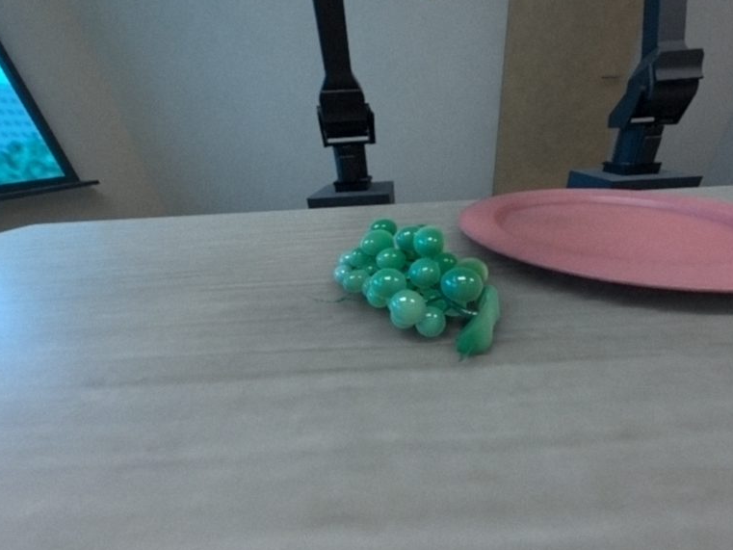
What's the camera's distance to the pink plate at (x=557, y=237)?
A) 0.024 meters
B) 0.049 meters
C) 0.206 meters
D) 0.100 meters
C
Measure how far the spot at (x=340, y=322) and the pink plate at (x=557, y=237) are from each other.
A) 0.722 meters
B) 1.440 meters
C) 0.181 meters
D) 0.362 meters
C
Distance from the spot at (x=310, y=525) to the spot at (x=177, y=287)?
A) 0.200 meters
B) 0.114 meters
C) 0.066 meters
A
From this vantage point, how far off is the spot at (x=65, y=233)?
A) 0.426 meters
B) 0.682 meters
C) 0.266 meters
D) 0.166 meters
A
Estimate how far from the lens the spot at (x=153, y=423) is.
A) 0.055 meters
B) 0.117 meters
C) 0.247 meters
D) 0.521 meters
B
